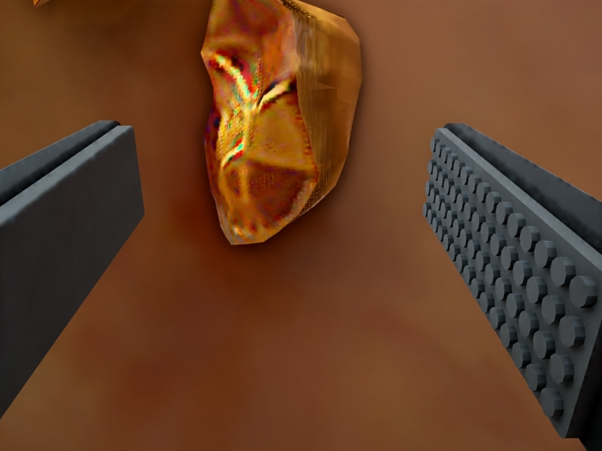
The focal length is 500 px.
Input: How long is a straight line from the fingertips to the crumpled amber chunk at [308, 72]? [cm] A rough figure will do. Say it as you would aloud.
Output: seven centimetres
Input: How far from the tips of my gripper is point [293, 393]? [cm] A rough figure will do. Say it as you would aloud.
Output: fourteen centimetres
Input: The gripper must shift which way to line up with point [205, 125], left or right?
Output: left
